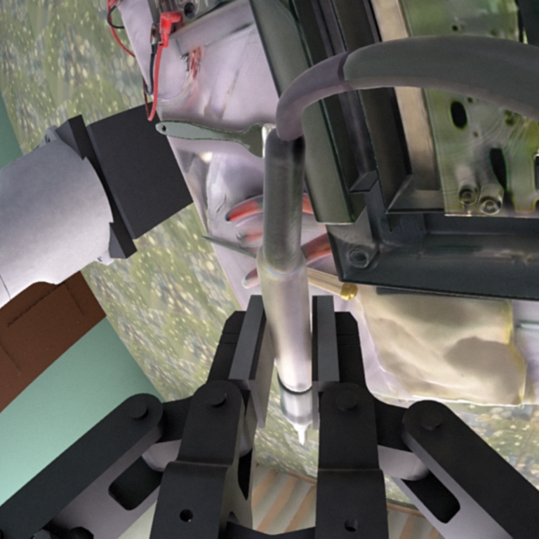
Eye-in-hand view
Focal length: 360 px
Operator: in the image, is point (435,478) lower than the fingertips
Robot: yes
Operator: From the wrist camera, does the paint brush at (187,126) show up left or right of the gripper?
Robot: left
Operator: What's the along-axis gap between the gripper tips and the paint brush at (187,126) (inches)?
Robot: 7
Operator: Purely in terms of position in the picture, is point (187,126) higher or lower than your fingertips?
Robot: higher
